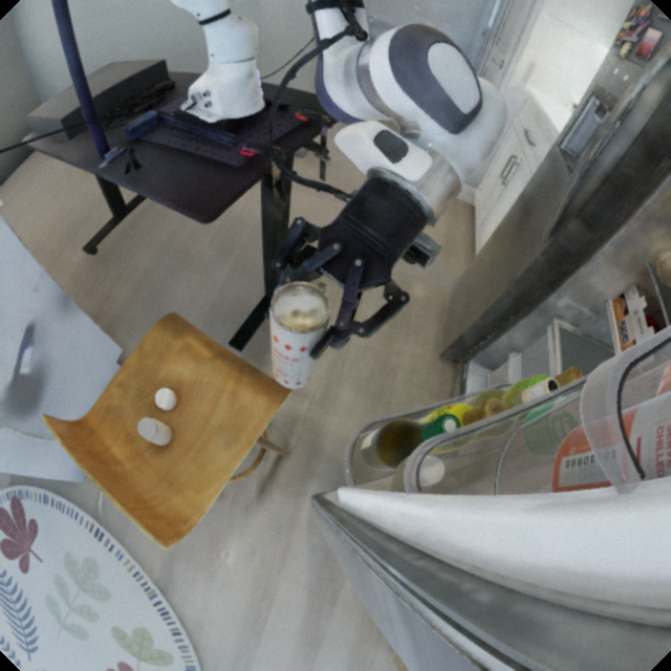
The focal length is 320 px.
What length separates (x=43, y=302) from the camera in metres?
0.637

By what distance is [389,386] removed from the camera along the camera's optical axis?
1.293 m

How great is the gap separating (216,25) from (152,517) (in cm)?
92.8

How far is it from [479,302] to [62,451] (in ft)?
5.329

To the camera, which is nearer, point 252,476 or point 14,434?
point 14,434

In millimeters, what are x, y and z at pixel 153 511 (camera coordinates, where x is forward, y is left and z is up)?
(450, 331, -320)

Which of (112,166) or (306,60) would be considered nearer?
(306,60)

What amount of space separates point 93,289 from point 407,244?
1658 millimetres

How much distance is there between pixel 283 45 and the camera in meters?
1.186

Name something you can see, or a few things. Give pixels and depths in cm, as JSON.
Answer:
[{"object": "dark rectangular block", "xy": [149, 117], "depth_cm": 58.5}, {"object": "wooden chair", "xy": [220, 403], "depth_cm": 60.3}]

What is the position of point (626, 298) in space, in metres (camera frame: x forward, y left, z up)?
(0.613, -0.805, 0.103)

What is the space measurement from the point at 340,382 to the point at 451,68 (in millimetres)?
1165

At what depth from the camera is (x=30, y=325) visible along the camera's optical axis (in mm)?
604

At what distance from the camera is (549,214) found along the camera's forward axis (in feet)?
2.213

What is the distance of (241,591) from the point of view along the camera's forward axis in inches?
34.13

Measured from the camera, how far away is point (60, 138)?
24.88 inches

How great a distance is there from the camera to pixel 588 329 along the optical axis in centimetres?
81.4

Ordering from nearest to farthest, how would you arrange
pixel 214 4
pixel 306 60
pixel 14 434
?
pixel 306 60, pixel 214 4, pixel 14 434
